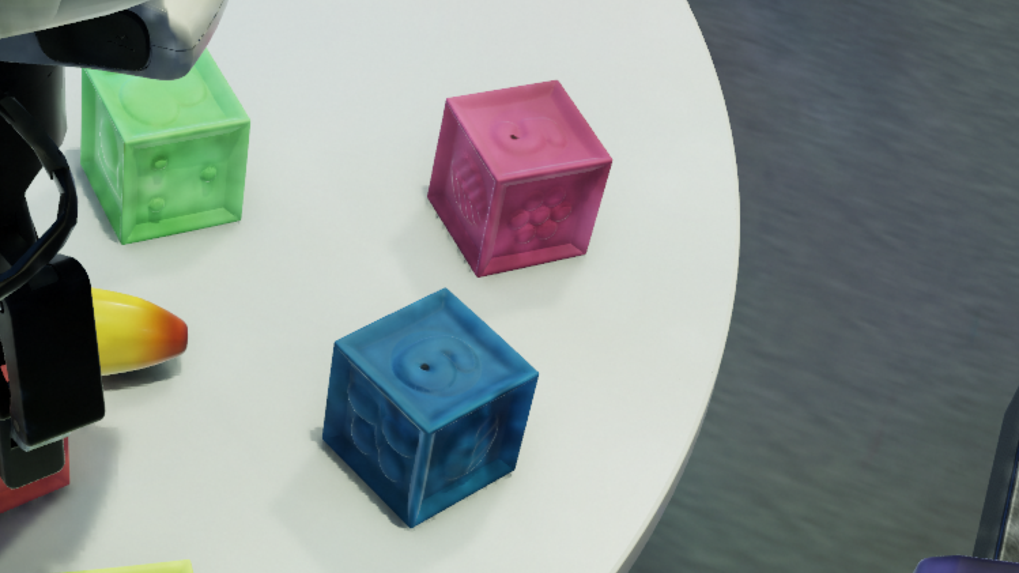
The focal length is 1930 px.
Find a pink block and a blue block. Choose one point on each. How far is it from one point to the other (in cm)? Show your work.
Pink block: pixel (538, 189), depth ≈ 79.1 cm
Blue block: pixel (453, 411), depth ≈ 68.6 cm
Offset across the image ≈ 10.4 cm
Depth offset = 79.1 − 68.6 = 10.5 cm
Distance = √(offset across the image² + depth offset²) = √(10.4² + 10.5²) = 14.8 cm
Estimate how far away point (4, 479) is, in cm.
64.5
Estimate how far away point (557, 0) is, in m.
0.948
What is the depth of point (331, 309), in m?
0.789
